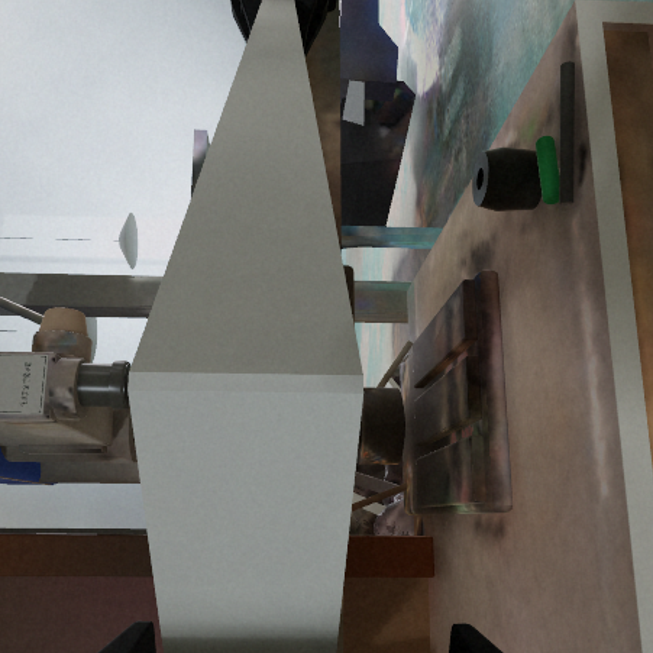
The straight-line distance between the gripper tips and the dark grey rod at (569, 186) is 44.4 centimeters.
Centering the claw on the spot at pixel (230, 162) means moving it 1.1 centimeters left and 7.7 centimeters up.
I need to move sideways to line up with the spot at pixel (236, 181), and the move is 0.9 centimeters left.
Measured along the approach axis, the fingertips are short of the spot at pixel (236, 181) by 0.6 centimeters.
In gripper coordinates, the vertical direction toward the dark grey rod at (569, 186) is up.
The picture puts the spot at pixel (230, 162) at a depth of 9.7 centimeters.
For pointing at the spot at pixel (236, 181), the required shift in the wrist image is up.
